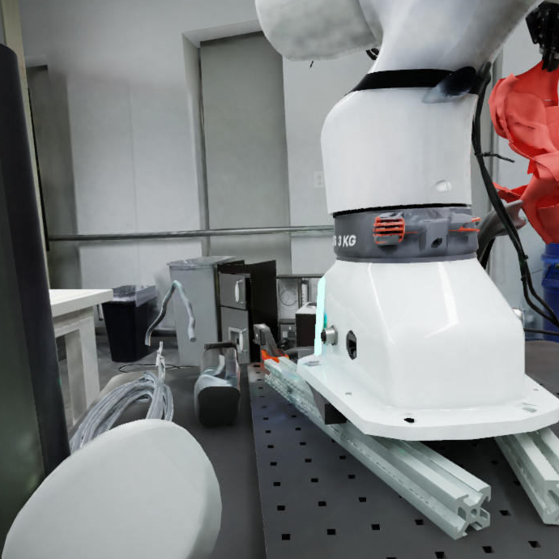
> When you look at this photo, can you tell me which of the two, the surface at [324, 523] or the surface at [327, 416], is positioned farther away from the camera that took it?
surface at [327, 416]
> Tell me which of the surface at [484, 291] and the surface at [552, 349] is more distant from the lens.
surface at [552, 349]
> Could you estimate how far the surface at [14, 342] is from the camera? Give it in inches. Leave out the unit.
7.1
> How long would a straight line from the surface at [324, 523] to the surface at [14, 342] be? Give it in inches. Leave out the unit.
7.4
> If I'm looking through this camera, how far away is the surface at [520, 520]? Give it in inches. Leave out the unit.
9.6
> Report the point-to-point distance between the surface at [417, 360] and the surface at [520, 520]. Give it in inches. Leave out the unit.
4.0
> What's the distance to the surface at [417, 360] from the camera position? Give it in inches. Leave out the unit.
11.0
